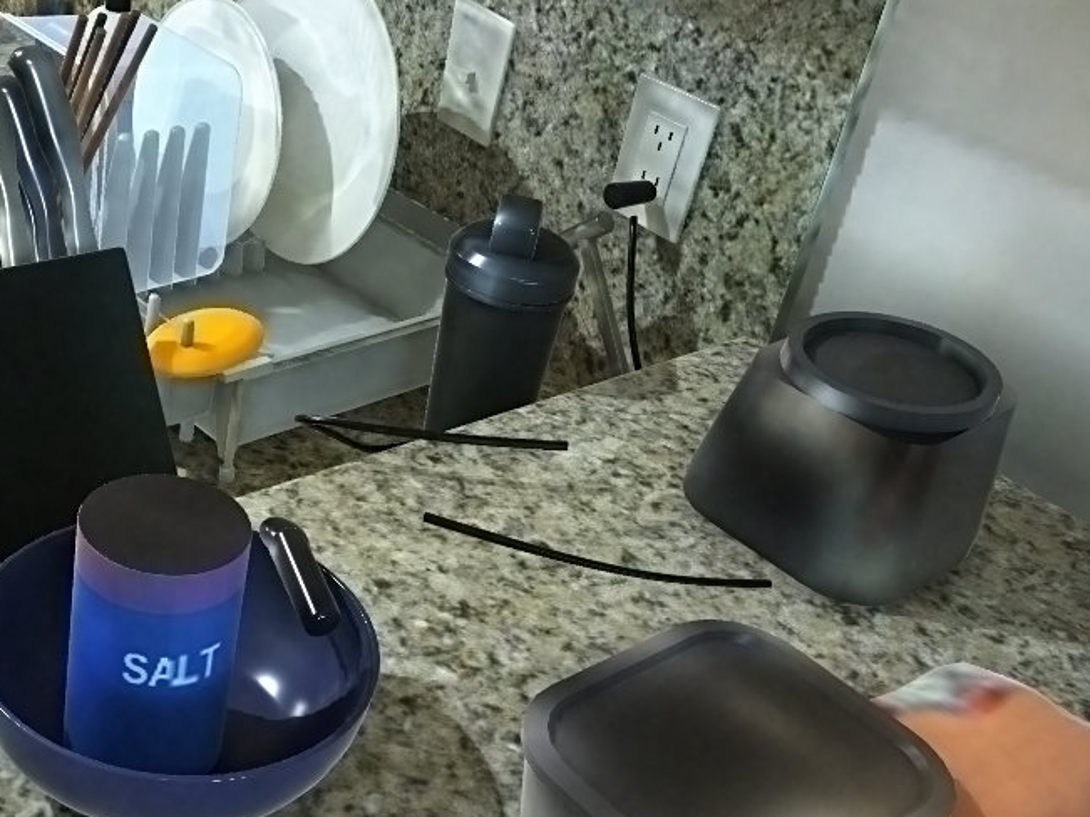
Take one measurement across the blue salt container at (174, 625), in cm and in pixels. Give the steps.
Real span ≈ 6.9 cm
Opposite edges: (72, 611), (237, 634)
Span in pixels = √((237 - 72)² + (634 - 611)²) = 167 px
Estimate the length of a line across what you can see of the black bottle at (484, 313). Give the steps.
Real span ≈ 8.2 cm
Opposite edges: (442, 308), (560, 323)
Span in pixels = √((560 - 442)² + (323 - 308)²) = 119 px
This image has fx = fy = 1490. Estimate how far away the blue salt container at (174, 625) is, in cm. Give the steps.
Depth = focal length × real span / span in pixels = 1490 × 6.9 / 167 = 61.6 cm
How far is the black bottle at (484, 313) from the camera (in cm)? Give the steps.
Depth = focal length × real span / span in pixels = 1490 × 8.2 / 119 = 102.7 cm
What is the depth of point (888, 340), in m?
0.905
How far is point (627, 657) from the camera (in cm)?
67.6
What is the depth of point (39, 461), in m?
0.835
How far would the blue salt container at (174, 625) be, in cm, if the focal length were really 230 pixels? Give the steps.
Depth = focal length × real span / span in pixels = 230 × 6.9 / 167 = 9.5 cm
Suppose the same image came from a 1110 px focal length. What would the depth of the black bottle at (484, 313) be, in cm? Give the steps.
Depth = focal length × real span / span in pixels = 1110 × 8.2 / 119 = 76.5 cm
